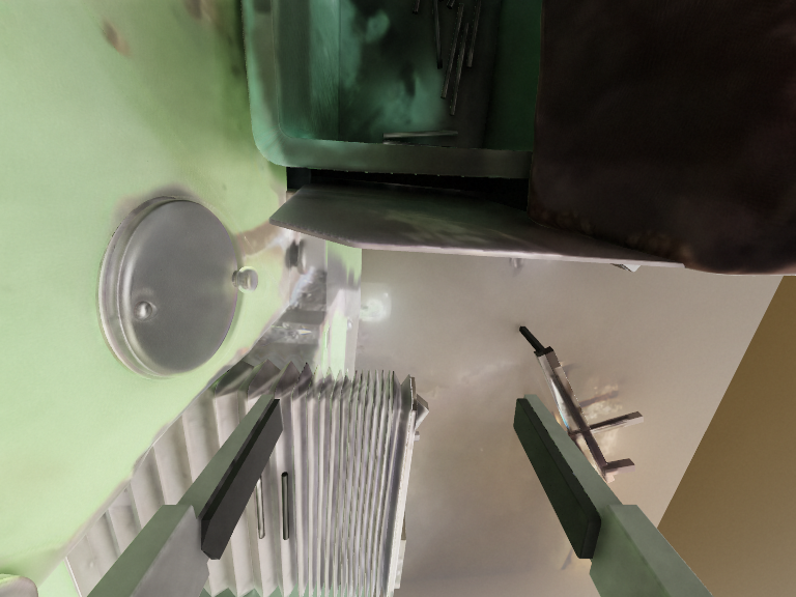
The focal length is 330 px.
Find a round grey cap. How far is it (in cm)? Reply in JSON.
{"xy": [164, 246], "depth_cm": 18.1}
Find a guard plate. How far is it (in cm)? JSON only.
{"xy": [435, 228], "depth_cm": 16.4}
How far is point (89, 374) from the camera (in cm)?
15.4
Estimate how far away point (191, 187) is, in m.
0.20
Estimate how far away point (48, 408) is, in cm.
13.6
